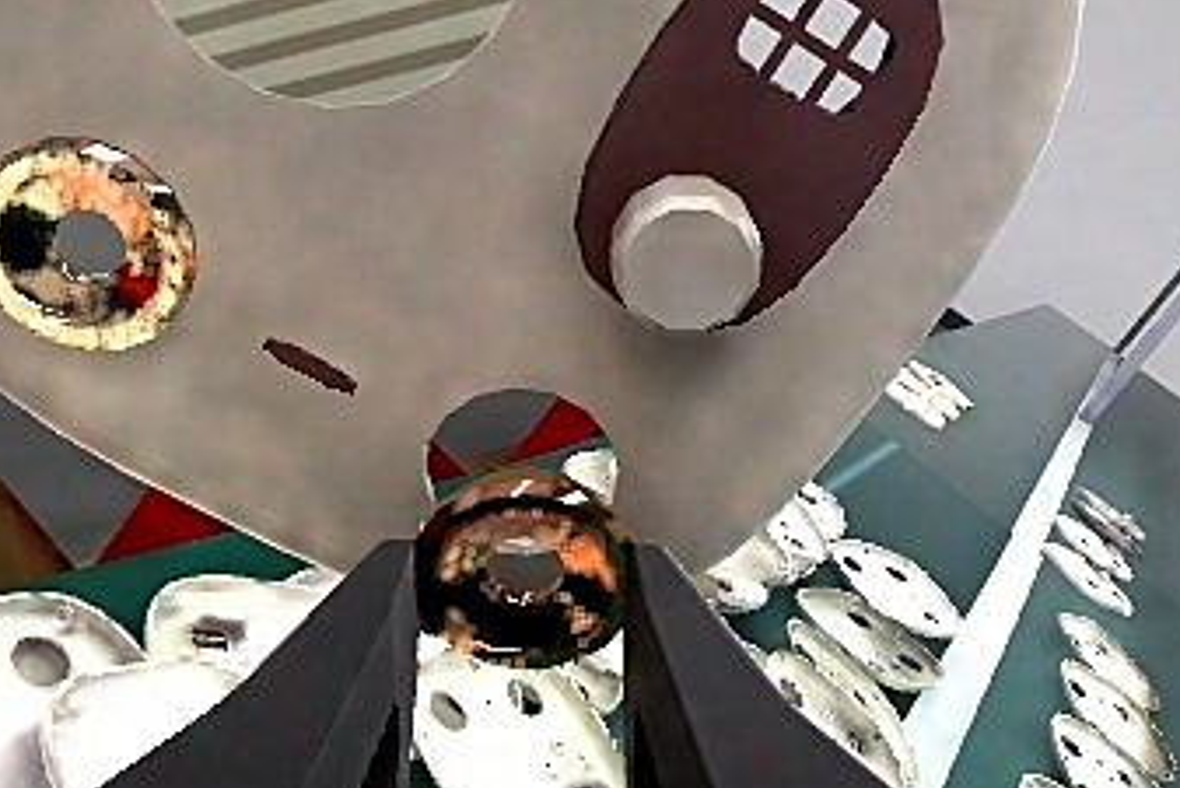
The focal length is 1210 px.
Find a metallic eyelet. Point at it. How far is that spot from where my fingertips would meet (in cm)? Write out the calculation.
Where the fingertips would meet: at (522, 593), depth ≈ 11.3 cm
Metallic eyelet: at (502, 516), depth ≈ 10.7 cm
Forward = object depth − fingertip depth = 10.7 − 11.3 = -0.6 cm
Right of the fingertips ≈ -0.1 cm
Down from the fingertips ≈ -0.8 cm
Distance = √(forward² + right² + down²) = √((-0.6)² + (-0.1)² + (-0.8)²) = 1.0 cm
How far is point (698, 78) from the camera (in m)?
0.107
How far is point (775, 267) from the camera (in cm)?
11.4
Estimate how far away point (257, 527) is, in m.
0.128
